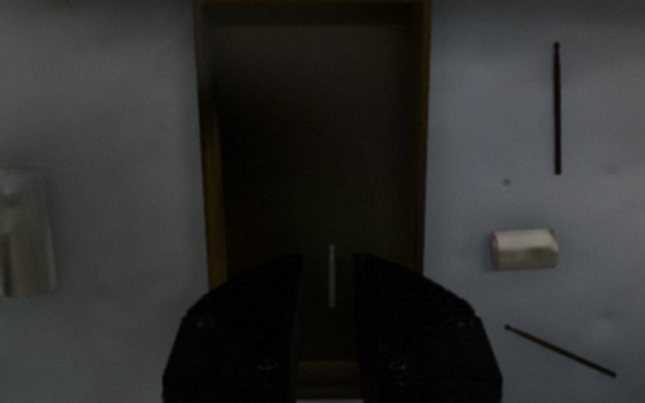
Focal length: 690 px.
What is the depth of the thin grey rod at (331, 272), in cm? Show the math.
Physical size ≈ 2.2 cm
Opposite edges: (331, 244), (331, 307)
Size in the image = 307 − 244 = 63 px
Distance from the camera = focal length × physical size / size in the image = 690 × 2.2 / 63 = 24.1 cm
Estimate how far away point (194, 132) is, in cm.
21.8
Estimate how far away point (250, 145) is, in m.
0.21
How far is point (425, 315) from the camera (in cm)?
16.1
